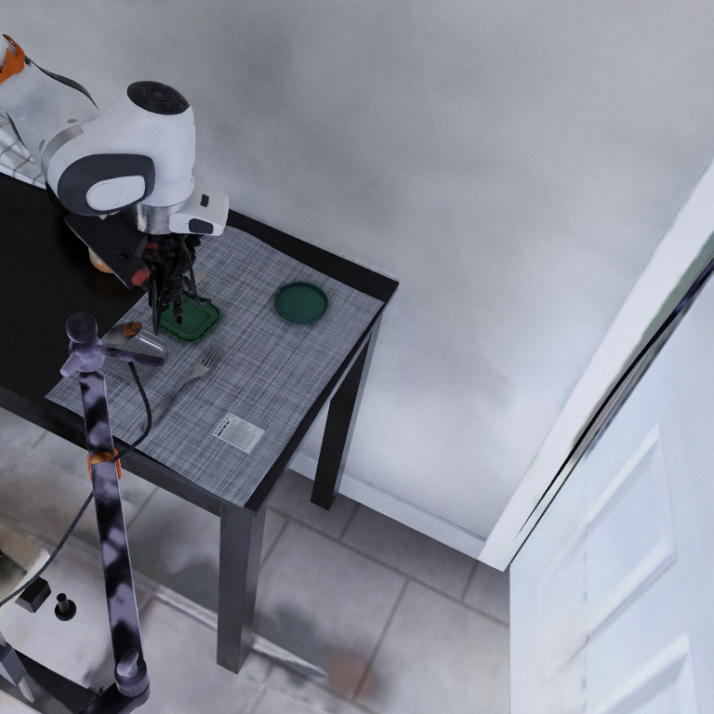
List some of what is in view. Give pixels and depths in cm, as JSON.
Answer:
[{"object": "green round dish", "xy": [290, 297], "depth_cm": 137.9}, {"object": "fork", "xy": [202, 369], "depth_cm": 126.6}]

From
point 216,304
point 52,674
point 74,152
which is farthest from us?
point 52,674

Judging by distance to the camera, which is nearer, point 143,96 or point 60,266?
point 143,96

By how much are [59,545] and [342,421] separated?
1014 millimetres

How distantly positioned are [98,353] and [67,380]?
58.7 cm

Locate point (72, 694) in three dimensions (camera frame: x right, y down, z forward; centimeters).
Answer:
(-52.3, 62.2, 155.2)

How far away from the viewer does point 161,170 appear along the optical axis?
98.1 centimetres

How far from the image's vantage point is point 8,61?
894mm

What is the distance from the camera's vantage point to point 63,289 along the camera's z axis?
132.9 centimetres

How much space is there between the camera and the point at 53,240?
54.75 inches

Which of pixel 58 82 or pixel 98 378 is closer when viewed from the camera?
pixel 98 378

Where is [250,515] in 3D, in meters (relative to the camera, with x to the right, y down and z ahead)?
(-0.145, 0.216, 1.151)

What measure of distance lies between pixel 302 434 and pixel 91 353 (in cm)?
57.5

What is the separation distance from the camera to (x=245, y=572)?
1.327 metres

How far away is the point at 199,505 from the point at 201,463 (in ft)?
0.296

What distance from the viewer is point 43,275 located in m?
1.341

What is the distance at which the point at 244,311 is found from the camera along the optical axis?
4.433 feet

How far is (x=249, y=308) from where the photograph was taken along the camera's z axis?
53.46 inches
